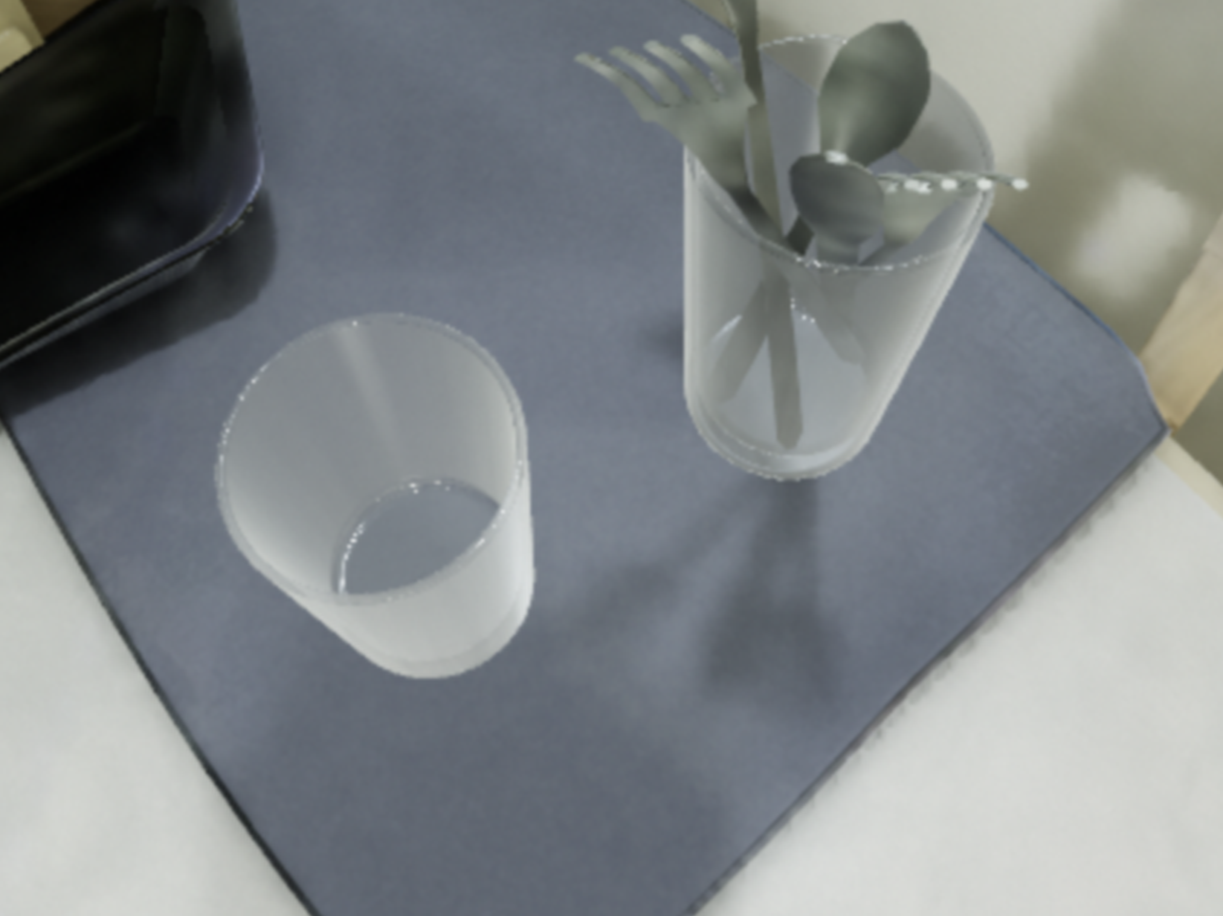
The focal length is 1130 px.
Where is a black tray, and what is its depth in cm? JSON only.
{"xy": [97, 111], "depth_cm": 41.1}
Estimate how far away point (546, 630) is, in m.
0.347
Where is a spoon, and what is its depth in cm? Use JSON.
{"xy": [862, 126], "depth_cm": 27.9}
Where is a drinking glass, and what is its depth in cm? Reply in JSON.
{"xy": [383, 479], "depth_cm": 34.7}
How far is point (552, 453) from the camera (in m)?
0.368
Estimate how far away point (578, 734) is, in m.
0.335
